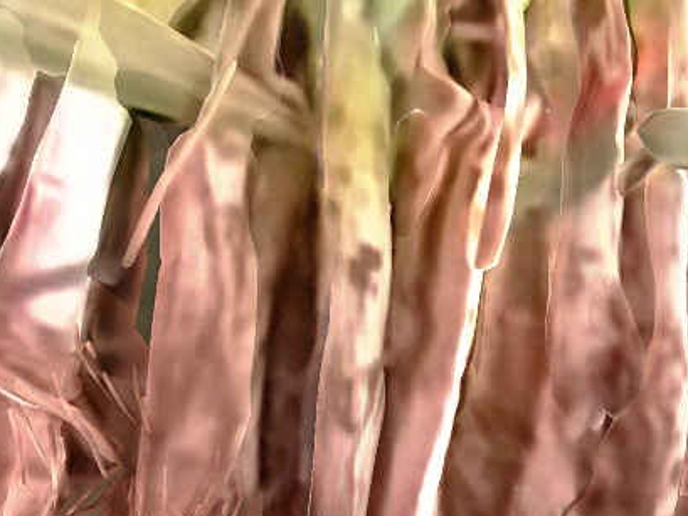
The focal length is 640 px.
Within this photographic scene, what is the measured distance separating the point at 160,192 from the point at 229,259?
0.031m

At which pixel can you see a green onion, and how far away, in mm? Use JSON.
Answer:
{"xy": [350, 466], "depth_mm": 195}

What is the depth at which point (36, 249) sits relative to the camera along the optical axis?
19.6 centimetres

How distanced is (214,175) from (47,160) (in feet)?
0.170

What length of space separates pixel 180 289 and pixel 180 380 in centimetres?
2.9

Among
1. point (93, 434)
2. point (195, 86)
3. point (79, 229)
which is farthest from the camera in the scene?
point (195, 86)

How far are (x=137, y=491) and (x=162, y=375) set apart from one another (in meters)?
0.036

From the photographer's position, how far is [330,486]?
19.3 cm

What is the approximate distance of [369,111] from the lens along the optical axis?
212 millimetres

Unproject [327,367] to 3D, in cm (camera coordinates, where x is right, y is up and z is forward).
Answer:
(-0.5, -3.5, 20.2)

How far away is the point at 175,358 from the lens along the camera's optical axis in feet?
0.640

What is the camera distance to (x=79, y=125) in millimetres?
210

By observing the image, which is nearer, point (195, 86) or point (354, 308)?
point (354, 308)

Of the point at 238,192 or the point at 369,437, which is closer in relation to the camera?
the point at 369,437

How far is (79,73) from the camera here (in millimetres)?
211

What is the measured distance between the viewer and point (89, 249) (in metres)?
0.209

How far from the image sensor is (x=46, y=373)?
188 mm

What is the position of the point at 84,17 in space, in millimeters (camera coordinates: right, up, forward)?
(-85, 78, 216)
